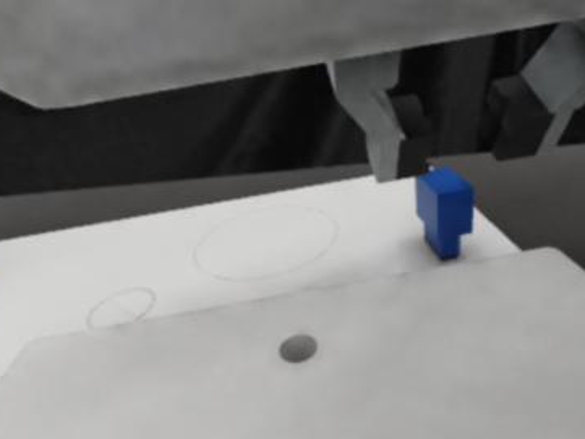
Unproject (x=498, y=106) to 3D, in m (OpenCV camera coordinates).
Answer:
(0.058, -0.031, 0.113)

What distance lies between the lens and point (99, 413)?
89 millimetres

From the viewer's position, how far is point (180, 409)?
0.283ft

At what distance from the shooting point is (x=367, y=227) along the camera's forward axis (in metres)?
0.171

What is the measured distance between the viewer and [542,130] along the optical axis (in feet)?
0.351

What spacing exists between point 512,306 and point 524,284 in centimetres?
1.0

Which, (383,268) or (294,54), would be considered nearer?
(294,54)

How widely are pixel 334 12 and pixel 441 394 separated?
72 millimetres

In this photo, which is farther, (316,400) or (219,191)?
(219,191)

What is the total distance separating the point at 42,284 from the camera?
6.94 inches

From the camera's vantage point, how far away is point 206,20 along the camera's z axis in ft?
0.223

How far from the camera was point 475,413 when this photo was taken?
0.072 metres

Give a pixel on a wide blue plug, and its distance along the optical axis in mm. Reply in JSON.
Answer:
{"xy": [441, 201], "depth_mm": 127}

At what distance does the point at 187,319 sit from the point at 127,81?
0.064 meters

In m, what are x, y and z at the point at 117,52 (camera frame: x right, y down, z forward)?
(-0.029, -0.027, 0.071)

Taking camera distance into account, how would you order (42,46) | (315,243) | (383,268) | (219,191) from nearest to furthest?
(42,46) < (383,268) < (315,243) < (219,191)

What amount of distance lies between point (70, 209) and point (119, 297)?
0.151 m

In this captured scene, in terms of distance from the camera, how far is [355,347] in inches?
3.63
